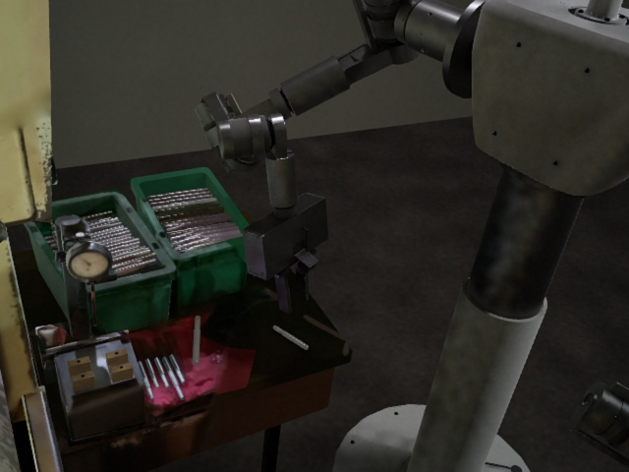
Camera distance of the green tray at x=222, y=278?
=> 1.30 m
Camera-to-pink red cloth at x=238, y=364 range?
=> 1.18 m
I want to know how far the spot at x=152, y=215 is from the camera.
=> 1.31 m
